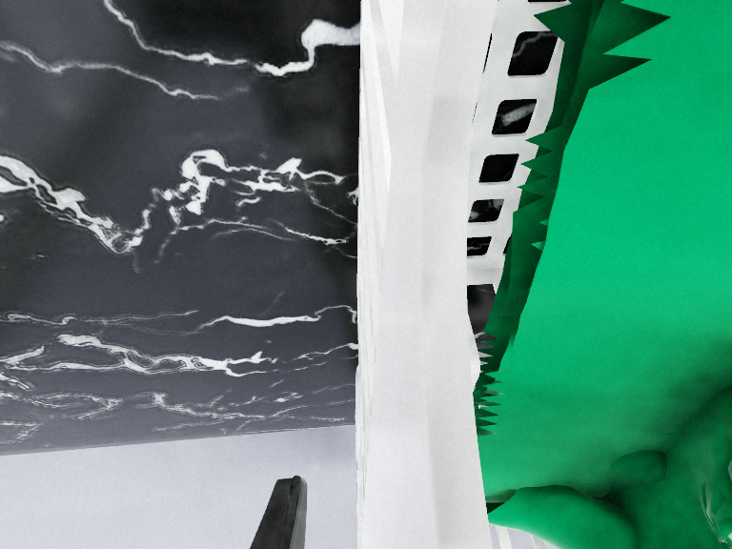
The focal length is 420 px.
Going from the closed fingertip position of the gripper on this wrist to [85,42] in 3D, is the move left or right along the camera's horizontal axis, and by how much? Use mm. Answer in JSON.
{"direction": "left", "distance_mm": 77}

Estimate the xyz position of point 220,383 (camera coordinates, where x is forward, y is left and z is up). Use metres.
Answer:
(0.272, 0.095, -0.071)

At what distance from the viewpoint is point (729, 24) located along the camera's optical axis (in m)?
0.069

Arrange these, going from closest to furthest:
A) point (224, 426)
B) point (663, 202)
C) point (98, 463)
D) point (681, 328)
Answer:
point (663, 202) → point (681, 328) → point (224, 426) → point (98, 463)

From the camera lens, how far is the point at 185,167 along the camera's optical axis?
0.508 feet

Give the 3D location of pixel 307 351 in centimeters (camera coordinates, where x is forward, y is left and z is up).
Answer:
(25.5, 3.6, -4.7)

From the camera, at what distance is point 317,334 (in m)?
0.243

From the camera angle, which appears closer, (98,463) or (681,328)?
(681,328)

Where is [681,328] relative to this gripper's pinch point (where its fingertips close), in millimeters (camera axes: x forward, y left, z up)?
(28, -98, 40)

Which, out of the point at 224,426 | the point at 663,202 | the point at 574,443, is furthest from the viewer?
the point at 224,426

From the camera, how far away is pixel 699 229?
0.329 feet

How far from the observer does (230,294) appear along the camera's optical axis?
209 mm

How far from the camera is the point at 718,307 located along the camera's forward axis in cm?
11.8

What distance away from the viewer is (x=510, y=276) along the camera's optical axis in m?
0.141

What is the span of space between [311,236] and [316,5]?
9.0cm

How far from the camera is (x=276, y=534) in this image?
0.255ft

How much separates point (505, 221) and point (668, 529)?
0.472ft

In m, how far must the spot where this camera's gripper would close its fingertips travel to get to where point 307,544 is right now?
0.265

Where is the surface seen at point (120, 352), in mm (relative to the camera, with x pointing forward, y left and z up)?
(235, 140, -44)

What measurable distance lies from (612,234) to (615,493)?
166 millimetres

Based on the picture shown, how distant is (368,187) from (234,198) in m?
0.093

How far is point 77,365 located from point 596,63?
28.0 cm

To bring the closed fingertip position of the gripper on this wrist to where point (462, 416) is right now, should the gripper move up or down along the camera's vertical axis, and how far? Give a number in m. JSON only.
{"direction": "up", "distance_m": 0.050}

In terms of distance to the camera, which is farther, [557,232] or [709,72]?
[557,232]

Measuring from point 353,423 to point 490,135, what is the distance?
10.34 inches

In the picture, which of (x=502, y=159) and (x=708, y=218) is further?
(x=502, y=159)

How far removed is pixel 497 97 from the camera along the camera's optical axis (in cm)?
13.5
